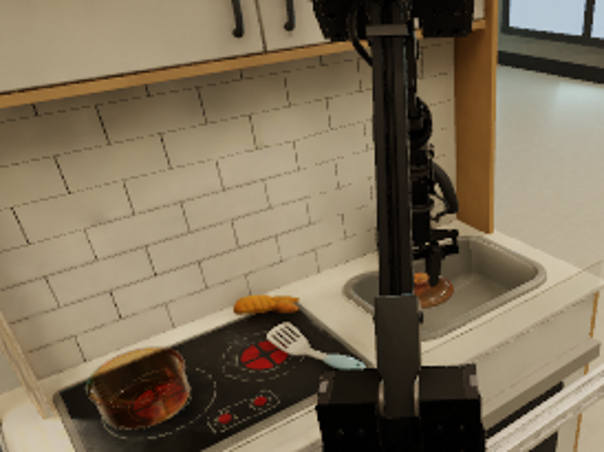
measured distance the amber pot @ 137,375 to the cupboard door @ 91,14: 13 inches
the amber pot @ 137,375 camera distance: 26 inches
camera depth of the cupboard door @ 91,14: 22 inches
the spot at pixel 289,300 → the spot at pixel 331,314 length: 2 inches
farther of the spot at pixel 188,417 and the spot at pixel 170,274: the spot at pixel 170,274
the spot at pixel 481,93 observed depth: 31 inches
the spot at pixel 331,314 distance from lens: 29 inches
